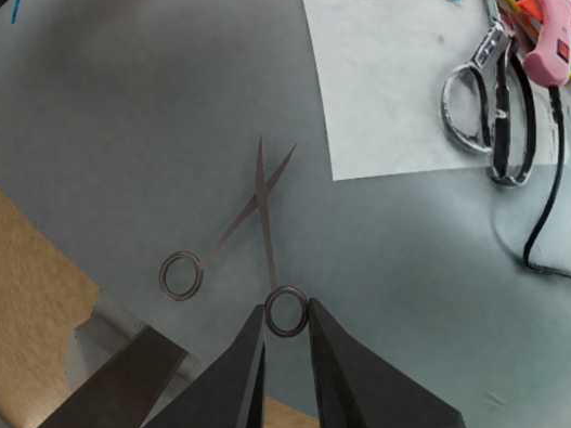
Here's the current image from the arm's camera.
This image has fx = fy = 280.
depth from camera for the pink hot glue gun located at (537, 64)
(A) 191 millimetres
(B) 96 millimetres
B
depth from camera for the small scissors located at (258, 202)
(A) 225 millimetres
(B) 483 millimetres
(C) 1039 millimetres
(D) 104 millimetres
D
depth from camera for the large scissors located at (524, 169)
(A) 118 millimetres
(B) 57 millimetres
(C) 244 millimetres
A
